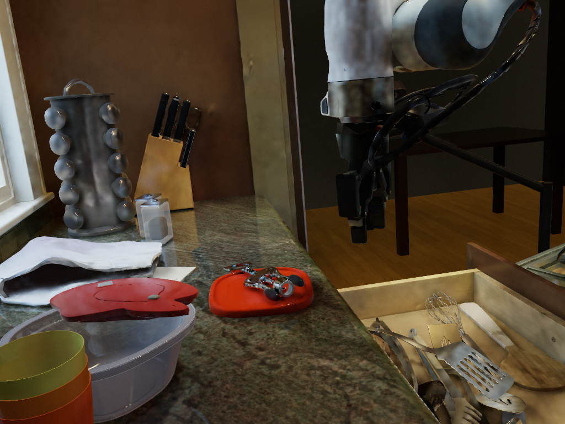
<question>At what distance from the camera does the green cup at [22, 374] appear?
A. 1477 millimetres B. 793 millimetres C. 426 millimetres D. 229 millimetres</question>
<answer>C.</answer>
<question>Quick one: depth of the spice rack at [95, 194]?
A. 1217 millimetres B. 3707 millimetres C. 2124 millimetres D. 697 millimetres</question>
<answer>A.</answer>
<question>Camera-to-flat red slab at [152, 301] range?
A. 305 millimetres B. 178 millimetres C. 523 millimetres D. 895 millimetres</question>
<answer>C.</answer>
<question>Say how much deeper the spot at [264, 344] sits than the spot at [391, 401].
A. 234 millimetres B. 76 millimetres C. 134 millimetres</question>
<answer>C.</answer>
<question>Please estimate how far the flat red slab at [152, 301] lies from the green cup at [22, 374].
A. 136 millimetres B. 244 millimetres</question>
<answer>A.</answer>
